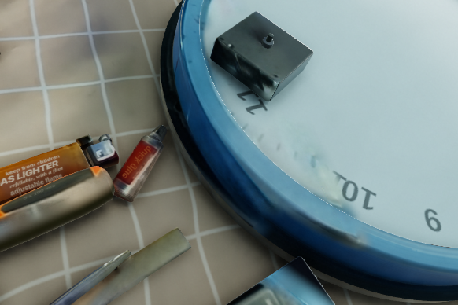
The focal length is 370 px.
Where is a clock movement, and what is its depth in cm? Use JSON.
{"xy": [267, 57], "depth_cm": 24.5}
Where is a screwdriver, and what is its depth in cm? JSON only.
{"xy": [54, 197], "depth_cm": 21.0}
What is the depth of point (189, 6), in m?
0.279
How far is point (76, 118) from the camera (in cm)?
27.0
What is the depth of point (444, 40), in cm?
33.2
